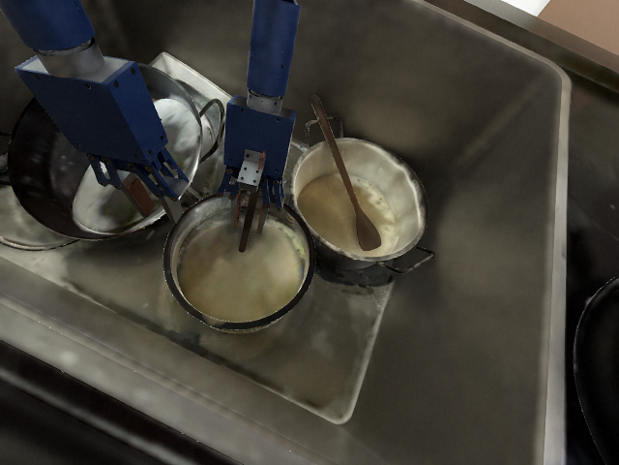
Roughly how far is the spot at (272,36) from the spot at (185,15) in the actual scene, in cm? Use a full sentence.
The distance separating the spot at (272,36) and the spot at (185,15) is roughly 36.3 cm.
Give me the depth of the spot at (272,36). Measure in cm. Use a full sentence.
The spot at (272,36) sits 29.5 cm from the camera.
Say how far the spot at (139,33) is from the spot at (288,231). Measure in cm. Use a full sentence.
Measured point to point, the spot at (139,33) and the spot at (288,231) are 53.2 cm apart.
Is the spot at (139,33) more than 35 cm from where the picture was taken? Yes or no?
yes
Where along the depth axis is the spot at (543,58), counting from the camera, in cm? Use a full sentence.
From where the picture was taken, the spot at (543,58) is about 38.3 cm away.
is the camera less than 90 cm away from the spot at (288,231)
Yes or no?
yes
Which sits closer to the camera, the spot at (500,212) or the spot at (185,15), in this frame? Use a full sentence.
Of the spot at (500,212) and the spot at (185,15), the one in front from the camera's view is the spot at (500,212).
